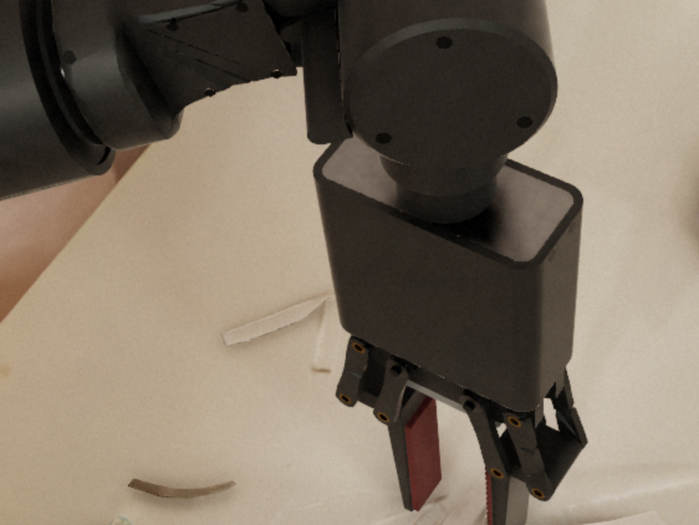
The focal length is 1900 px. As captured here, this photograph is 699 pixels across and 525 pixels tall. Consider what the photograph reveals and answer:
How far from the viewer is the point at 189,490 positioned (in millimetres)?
897

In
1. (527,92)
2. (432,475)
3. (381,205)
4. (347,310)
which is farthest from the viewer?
(432,475)

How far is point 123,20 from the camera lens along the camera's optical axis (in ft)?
1.836

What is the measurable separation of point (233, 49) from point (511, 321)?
0.586 ft

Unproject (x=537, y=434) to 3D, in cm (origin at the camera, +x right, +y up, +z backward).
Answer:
(7.9, -7.2, -79.7)

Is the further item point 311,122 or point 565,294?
point 565,294

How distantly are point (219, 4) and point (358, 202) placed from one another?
0.493 ft

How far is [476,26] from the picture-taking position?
50.5cm

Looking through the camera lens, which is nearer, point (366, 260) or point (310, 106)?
point (310, 106)

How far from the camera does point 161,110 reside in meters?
0.579

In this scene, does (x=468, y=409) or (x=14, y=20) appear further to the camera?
(x=468, y=409)

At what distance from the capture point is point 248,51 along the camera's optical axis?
0.569 meters

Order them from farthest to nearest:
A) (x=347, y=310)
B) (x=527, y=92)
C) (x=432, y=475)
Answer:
(x=432, y=475) > (x=347, y=310) > (x=527, y=92)

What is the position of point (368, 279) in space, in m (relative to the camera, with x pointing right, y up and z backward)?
(0.007, -0.006, -0.730)

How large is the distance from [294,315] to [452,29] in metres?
0.469

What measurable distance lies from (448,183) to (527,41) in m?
0.151

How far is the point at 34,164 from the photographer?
0.571 meters

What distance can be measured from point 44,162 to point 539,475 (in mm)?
293

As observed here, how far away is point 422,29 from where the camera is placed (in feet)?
1.659

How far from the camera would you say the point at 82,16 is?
55.6cm

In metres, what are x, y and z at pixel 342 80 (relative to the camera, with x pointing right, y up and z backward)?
(-0.002, 0.050, -0.527)

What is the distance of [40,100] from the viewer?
556 mm

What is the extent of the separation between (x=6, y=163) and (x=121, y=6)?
0.193 feet
